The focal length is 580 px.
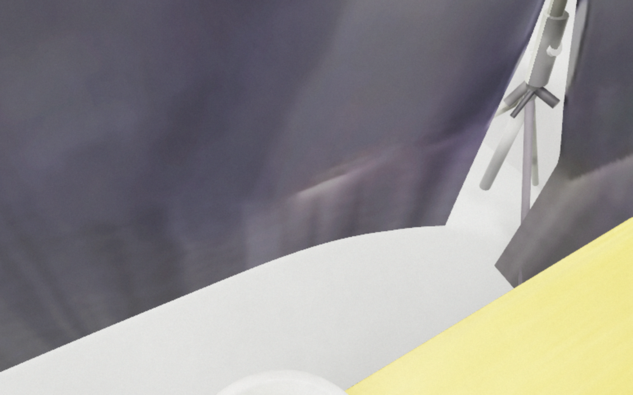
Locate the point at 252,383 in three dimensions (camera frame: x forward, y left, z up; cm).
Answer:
(10.4, 1.2, -3.4)

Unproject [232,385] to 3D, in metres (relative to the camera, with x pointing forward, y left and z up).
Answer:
(0.104, 0.015, -0.034)

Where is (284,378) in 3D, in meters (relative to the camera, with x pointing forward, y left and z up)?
(0.105, 0.006, -0.033)

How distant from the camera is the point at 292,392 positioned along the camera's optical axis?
10.9 centimetres

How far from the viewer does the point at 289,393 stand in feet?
0.36

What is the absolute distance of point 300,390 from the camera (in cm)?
10.8

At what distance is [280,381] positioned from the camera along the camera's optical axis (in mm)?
105

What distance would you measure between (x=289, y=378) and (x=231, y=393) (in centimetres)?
1.1

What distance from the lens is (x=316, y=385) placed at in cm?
10.5

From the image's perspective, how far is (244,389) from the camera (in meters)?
0.10

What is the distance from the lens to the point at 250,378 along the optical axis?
105 millimetres

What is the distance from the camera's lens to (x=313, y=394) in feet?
0.35

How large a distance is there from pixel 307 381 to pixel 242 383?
0.01 meters

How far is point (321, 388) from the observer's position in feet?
0.34
